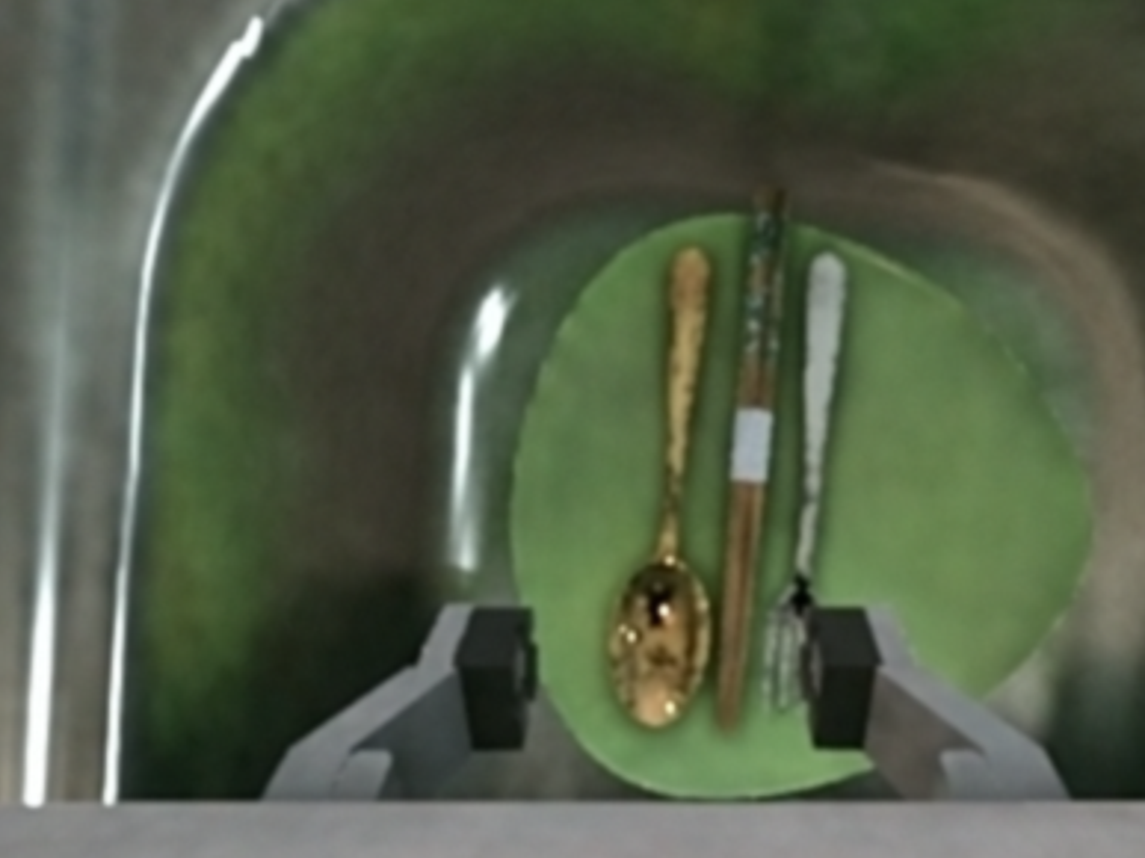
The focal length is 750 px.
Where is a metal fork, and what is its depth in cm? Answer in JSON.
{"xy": [826, 306], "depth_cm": 30.6}
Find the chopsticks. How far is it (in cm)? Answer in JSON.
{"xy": [758, 365], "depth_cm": 30.4}
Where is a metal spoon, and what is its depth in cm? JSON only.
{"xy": [652, 637], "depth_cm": 31.7}
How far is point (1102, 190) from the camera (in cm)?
29.4
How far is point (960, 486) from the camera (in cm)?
32.2
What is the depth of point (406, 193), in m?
0.263
